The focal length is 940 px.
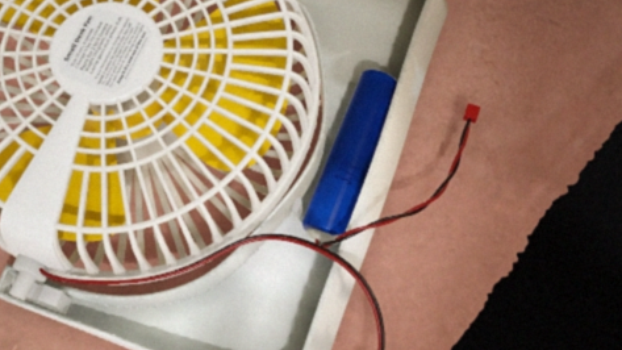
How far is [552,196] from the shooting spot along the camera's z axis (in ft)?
1.309

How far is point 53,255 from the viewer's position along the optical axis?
0.348m

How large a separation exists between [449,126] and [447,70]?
28 mm

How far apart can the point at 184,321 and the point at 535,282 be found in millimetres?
830

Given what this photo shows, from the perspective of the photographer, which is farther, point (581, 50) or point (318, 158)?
point (581, 50)

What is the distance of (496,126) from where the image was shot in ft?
1.346

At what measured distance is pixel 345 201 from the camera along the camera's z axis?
0.378 meters

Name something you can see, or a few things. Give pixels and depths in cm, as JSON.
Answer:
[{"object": "blue battery", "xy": [330, 184], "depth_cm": 38.0}, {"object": "white fan", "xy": [115, 33], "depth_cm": 36.3}]

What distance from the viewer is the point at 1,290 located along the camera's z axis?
378mm

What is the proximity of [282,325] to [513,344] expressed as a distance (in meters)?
0.791

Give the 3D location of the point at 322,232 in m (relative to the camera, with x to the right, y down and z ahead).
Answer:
(0.005, 0.023, 0.376)

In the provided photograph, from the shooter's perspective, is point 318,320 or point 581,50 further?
point 581,50

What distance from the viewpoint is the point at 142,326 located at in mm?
379

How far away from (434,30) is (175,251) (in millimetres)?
150

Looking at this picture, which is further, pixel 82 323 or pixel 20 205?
pixel 82 323

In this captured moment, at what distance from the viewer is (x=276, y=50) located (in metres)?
0.364

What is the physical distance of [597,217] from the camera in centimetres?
116.9

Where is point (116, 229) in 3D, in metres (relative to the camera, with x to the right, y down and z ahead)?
(-0.071, 0.020, 0.341)
